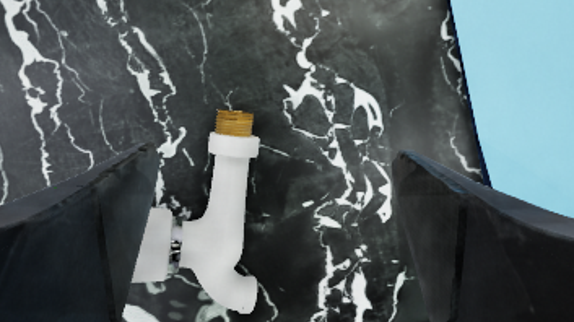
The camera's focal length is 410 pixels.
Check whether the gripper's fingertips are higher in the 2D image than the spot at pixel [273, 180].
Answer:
Yes.
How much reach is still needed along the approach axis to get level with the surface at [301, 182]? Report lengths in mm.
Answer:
Roughly 34 mm.
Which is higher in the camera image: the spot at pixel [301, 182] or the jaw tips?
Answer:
The jaw tips are higher in the camera image.
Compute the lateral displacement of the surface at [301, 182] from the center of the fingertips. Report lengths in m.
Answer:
For the surface at [301, 182]: 0.019 m to the right.
